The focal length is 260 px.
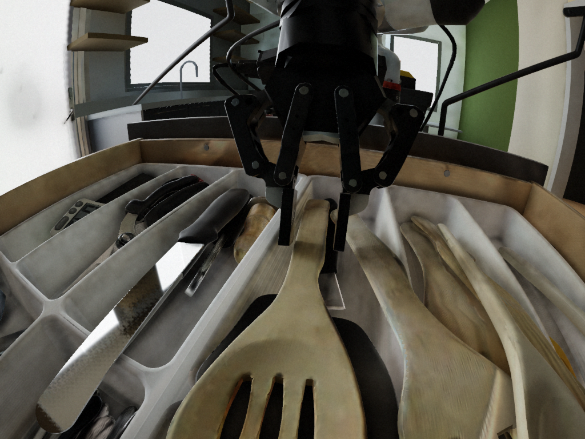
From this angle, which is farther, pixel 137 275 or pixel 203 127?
pixel 203 127

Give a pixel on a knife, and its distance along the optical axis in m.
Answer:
[193, 238], 0.180 m

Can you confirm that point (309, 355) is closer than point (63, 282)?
Yes

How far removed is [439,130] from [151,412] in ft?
3.452

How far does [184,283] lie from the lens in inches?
7.76

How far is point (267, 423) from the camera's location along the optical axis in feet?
0.220

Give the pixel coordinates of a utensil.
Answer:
(97, 430)

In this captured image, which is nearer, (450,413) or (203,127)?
(450,413)

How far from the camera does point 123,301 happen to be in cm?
11.6

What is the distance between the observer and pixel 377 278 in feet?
0.462

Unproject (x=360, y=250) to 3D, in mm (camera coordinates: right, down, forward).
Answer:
(47, 21, 173)

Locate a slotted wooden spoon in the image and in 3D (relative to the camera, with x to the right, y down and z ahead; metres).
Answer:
(280,339), at (-0.005, 0.049, 0.097)

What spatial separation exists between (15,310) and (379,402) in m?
0.293

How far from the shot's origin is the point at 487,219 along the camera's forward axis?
27.0cm

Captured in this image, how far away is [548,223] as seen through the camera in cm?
20.3

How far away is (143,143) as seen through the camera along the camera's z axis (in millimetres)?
362

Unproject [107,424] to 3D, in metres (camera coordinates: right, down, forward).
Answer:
(-0.098, 0.109, 0.080)

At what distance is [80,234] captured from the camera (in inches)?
7.54

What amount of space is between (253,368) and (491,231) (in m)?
0.339

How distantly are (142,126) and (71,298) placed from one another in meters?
0.345
